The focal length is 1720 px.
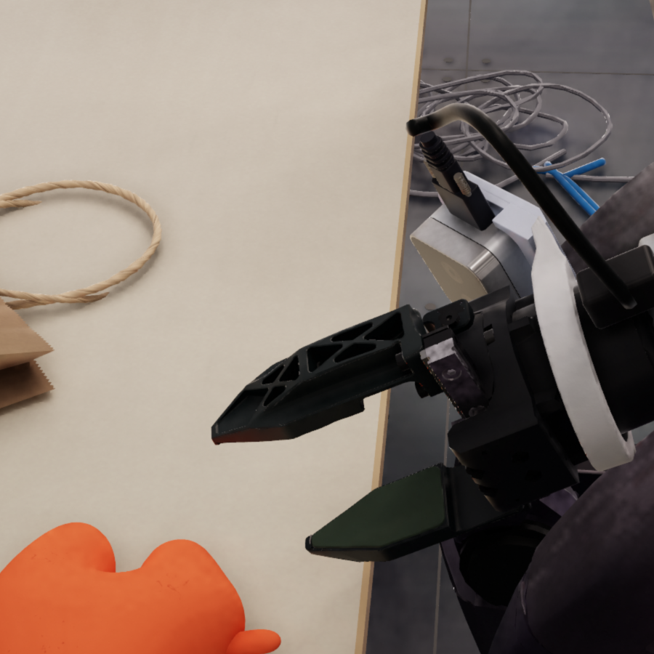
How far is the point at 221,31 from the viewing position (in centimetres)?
102.2

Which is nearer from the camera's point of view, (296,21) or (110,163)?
(110,163)

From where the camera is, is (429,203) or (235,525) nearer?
(235,525)

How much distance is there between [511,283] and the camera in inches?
22.81

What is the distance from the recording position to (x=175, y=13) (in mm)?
1041

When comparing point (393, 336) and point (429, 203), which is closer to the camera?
point (393, 336)

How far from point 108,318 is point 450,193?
27.4 centimetres

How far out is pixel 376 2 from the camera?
3.432ft

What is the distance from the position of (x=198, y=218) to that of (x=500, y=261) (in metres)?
0.32

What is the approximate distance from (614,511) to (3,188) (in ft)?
1.18

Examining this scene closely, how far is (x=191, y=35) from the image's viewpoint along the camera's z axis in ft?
3.34

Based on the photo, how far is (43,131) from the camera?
93.9 centimetres

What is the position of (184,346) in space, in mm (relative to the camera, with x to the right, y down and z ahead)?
(-66, 9, 788)

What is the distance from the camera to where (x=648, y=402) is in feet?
1.71

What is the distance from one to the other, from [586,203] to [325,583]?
1608mm

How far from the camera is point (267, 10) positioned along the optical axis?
3.417ft

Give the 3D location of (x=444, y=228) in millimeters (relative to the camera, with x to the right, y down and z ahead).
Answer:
(40, -34, 589)
